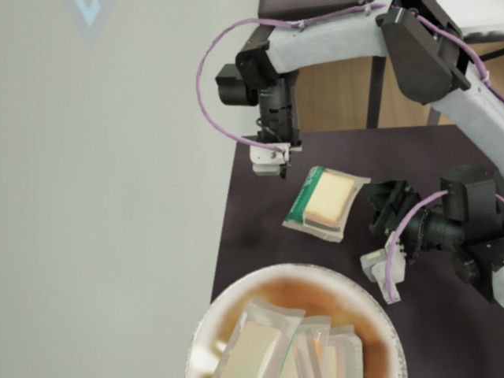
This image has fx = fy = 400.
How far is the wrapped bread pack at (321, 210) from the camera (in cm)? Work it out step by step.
Real span ≈ 13.8 cm
Edge pixels: (311, 233), (341, 171)
Span in pixels = √((341 − 311)² + (233 − 171)²) = 69 px
Depth = focal length × real span / span in pixels = 400 × 13.8 / 69 = 80.0 cm
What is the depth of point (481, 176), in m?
0.515
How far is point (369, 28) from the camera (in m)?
0.494
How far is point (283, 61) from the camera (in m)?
0.591
